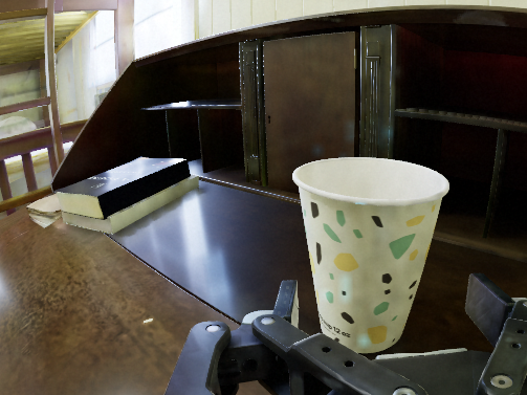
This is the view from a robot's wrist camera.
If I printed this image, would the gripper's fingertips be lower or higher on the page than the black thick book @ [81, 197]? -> lower
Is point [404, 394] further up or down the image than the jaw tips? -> down
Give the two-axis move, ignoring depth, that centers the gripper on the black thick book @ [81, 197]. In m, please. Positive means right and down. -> (-0.336, -0.017)
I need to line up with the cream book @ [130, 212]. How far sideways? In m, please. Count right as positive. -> -0.277
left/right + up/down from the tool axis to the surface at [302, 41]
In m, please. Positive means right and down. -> (-0.054, -0.210)
